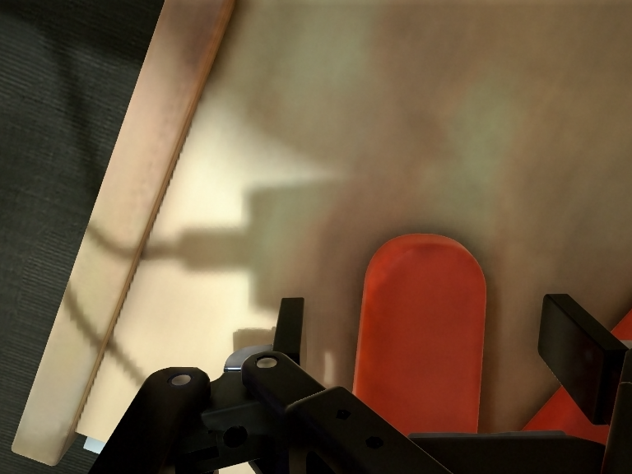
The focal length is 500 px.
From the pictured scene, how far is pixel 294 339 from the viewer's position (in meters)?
0.13

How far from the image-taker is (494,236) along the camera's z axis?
0.555 ft

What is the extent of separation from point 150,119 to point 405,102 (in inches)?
3.11

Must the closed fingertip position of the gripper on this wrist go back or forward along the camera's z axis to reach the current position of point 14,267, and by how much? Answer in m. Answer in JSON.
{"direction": "forward", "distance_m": 0.740}

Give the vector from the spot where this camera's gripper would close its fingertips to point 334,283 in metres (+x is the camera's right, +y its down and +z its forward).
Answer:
(-0.028, -0.009, 0.005)

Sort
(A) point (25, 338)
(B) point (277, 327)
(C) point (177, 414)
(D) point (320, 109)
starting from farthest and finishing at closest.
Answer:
(A) point (25, 338) > (D) point (320, 109) > (B) point (277, 327) > (C) point (177, 414)

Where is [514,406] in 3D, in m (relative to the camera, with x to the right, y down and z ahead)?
(0.074, 0.063, 0.186)

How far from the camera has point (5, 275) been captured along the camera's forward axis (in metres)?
0.91

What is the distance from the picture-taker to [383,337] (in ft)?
0.52

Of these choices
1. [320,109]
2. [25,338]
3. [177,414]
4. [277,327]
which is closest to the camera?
[177,414]

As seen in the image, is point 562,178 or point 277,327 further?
point 562,178

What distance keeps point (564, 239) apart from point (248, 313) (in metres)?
0.11

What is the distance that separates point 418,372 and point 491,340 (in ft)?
0.12

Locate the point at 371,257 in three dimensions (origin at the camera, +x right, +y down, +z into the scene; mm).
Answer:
(19, 7, 172)

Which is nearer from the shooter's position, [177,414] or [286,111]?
[177,414]

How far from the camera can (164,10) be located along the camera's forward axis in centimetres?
14.7

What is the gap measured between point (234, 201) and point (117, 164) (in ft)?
0.12

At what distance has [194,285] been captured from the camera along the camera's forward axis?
17.6cm

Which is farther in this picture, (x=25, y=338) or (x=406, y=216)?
(x=25, y=338)

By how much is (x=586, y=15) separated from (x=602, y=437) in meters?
0.14

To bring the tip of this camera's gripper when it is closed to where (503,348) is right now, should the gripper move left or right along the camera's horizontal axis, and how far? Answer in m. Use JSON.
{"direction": "right", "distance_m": 0.033}

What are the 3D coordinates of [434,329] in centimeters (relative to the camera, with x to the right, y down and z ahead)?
(3.7, 2.9, 15.8)

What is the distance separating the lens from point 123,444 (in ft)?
0.30

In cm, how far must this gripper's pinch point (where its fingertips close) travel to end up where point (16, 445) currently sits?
15.4

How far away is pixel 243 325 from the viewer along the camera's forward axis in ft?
0.59

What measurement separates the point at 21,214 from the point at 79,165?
13.9 cm

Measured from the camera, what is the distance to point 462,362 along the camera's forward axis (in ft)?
0.53
